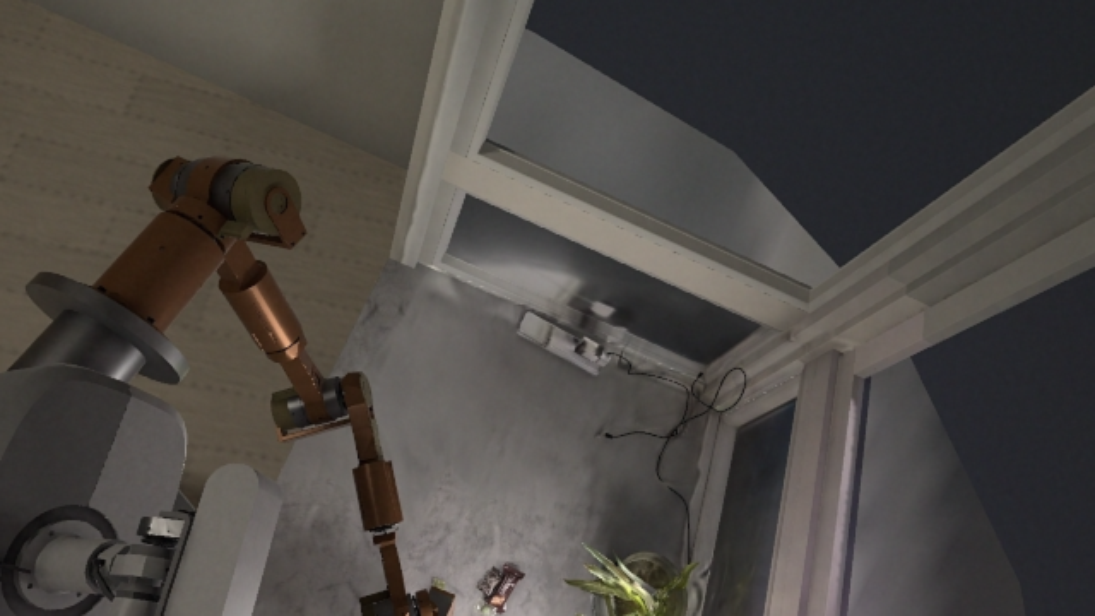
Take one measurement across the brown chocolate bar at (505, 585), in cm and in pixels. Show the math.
Physical size ≈ 7.7 cm
Endpoints: (494, 606), (514, 569)
Size in the image = √((514 − 494)² + (606 − 569)²) = 42 px
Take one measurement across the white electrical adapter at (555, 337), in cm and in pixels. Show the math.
Physical size ≈ 21.2 cm
Endpoints: (521, 319), (605, 364)
Size in the image = √((605 − 521)² + (364 − 319)²) = 95 px
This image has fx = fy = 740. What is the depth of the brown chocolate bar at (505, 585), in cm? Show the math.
Distance from the camera = focal length × physical size / size in the image = 740 × 7.7 / 42 = 135.7 cm
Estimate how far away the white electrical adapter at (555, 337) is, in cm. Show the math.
Distance from the camera = focal length × physical size / size in the image = 740 × 21.2 / 95 = 165.1 cm
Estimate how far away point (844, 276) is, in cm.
128.2
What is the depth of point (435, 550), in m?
1.429
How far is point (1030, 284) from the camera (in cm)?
97.7
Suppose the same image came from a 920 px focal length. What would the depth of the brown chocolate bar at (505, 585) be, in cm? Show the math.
Distance from the camera = focal length × physical size / size in the image = 920 × 7.7 / 42 = 168.7 cm
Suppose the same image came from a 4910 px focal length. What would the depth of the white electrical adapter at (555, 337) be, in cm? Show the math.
Distance from the camera = focal length × physical size / size in the image = 4910 × 21.2 / 95 = 1095.7 cm
